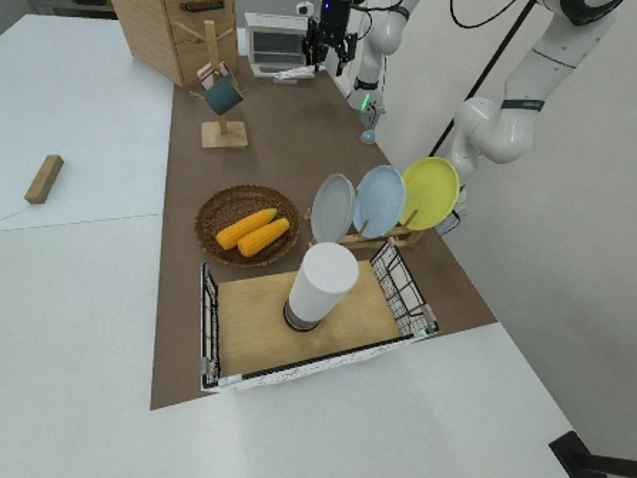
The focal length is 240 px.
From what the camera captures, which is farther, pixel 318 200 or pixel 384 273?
pixel 318 200

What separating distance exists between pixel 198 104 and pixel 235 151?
13.89 inches

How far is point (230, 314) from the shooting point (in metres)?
0.391

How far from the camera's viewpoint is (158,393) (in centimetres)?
44.0

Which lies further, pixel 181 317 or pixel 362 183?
pixel 362 183

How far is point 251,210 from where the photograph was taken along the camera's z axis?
0.700 meters

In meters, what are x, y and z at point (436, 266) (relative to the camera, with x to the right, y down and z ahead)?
(0.331, 0.076, 0.720)

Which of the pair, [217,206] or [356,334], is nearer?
[356,334]

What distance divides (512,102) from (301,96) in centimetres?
83.7

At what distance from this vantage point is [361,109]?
136.9 centimetres

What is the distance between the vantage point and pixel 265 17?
1187 millimetres

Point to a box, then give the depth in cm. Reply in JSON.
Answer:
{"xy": [237, 327], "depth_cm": 38.3}

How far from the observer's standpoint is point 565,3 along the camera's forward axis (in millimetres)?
494

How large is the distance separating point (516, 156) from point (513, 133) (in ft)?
0.210

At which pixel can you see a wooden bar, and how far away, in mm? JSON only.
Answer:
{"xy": [47, 170], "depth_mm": 629}

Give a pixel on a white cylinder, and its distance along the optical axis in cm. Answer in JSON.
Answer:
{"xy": [309, 291], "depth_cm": 26.8}

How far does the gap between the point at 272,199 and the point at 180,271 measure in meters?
0.323

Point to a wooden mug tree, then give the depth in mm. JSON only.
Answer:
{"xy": [213, 140], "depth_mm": 840}

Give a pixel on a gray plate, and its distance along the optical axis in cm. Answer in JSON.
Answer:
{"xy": [329, 216], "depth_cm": 64.1}

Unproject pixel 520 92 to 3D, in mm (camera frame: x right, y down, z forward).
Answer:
(515, -376, 649)

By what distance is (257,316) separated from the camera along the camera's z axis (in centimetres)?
39.9

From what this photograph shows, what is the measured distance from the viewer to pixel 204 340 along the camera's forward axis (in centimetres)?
28.3
